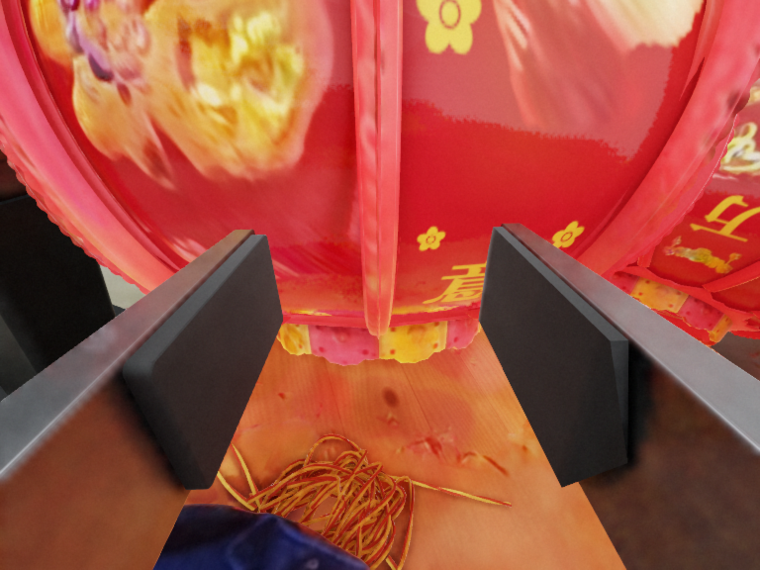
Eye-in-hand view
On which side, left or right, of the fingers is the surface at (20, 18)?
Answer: left
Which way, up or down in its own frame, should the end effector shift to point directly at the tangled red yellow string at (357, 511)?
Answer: down
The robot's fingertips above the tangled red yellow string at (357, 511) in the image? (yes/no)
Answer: yes
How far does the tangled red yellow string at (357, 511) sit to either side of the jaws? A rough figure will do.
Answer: left by 2 centimetres
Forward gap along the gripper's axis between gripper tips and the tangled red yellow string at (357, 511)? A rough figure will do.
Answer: 9 centimetres
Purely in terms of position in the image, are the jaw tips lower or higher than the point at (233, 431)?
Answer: higher
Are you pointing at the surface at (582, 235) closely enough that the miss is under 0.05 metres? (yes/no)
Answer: no
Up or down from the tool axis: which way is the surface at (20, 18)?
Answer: up
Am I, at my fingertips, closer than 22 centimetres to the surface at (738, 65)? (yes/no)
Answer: yes
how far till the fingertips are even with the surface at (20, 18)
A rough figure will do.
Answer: 9 centimetres
